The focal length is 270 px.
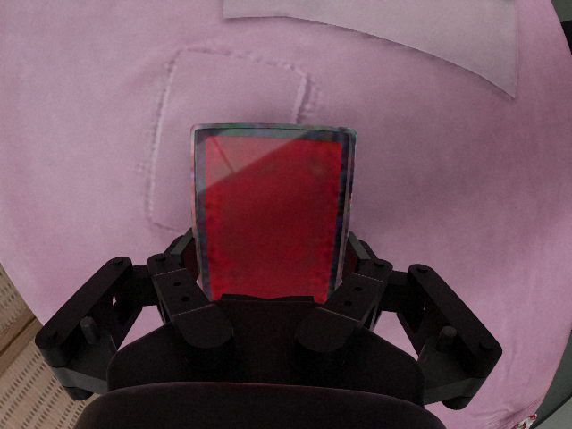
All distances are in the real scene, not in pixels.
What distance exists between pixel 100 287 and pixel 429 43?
232 mm

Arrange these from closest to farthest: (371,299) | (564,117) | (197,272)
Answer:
1. (371,299)
2. (197,272)
3. (564,117)

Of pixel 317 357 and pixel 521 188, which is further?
pixel 521 188

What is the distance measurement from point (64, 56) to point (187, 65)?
0.392 feet

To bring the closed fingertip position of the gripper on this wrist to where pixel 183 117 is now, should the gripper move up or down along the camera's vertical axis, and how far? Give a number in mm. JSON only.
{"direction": "up", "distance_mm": 82}

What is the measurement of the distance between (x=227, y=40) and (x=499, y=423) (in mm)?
848

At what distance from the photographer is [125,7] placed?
134 millimetres

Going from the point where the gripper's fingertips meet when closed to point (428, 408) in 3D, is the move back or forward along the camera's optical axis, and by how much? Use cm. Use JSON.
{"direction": "forward", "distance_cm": 13.1}

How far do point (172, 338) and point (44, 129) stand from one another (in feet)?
0.75

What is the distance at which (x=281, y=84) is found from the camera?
160 mm

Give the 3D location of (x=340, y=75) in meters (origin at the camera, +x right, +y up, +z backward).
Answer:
(0.036, 0.091, -0.158)

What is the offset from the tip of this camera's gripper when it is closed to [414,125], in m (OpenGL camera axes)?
(0.098, 0.079, -0.015)

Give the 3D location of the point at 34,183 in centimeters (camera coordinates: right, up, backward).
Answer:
(-23.4, 2.9, -17.3)

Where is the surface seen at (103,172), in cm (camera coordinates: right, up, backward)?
(-14.1, 3.3, -17.4)

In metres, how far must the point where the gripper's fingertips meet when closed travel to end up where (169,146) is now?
0.10

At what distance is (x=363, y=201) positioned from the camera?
185 millimetres

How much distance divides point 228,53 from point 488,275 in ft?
0.97

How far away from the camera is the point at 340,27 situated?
0.15 m

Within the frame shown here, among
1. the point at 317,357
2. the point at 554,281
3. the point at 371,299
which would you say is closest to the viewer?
the point at 317,357

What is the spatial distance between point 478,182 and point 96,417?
0.25 meters

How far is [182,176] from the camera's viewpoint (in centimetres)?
17.7

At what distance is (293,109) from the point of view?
0.541ft

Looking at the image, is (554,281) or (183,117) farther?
(554,281)

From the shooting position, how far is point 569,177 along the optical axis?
17.9 centimetres

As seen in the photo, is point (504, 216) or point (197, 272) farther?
point (504, 216)

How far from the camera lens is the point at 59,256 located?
0.643 feet

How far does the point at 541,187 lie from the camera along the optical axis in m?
0.18
